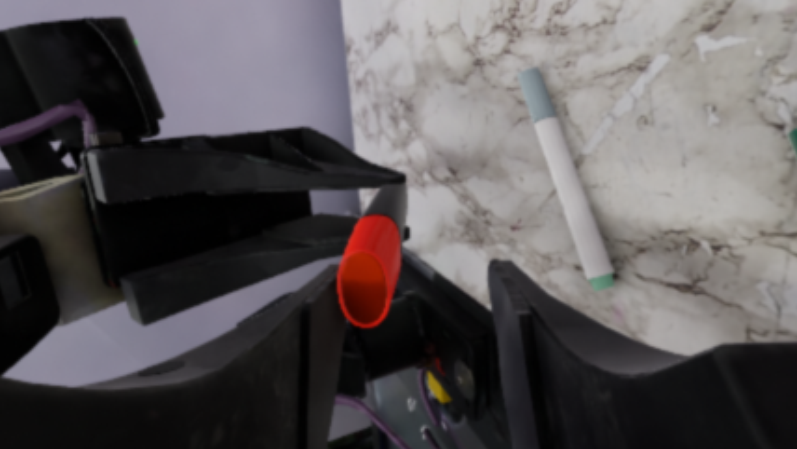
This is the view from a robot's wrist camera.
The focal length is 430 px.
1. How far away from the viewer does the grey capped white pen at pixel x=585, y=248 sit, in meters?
0.216 meters
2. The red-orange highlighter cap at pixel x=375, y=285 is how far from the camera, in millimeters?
127 millimeters
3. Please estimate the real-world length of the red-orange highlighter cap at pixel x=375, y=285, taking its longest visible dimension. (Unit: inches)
1.5 inches
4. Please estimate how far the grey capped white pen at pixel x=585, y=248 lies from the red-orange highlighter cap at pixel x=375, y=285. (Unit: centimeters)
12.5 centimeters
